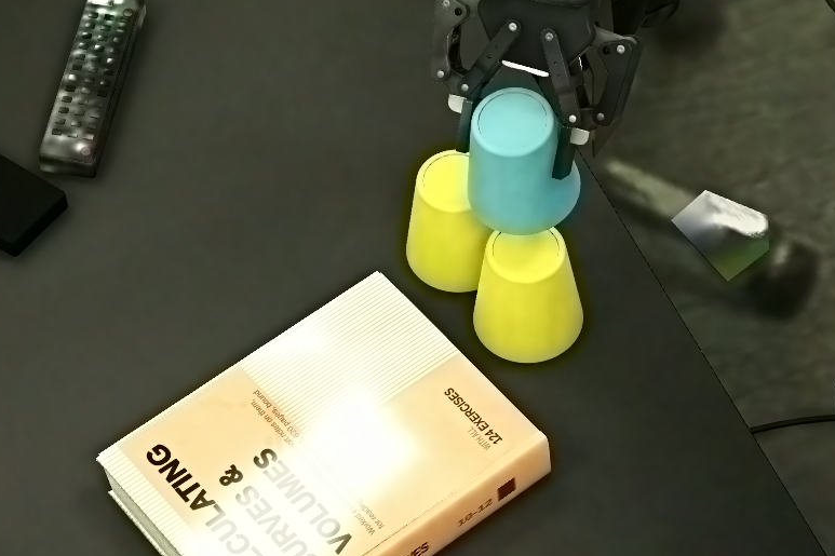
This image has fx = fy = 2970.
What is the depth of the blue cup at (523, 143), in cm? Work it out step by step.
Physical size ≈ 10.4 cm
Opposite edges: (523, 88), (523, 235)
Size in the image = 235 − 88 = 147 px
Distance = focal length × physical size ÷ size in the image = 2970 × 10.4 ÷ 147 = 210.1 cm
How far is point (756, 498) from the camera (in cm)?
201.0
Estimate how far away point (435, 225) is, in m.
2.088
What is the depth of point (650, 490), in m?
2.017
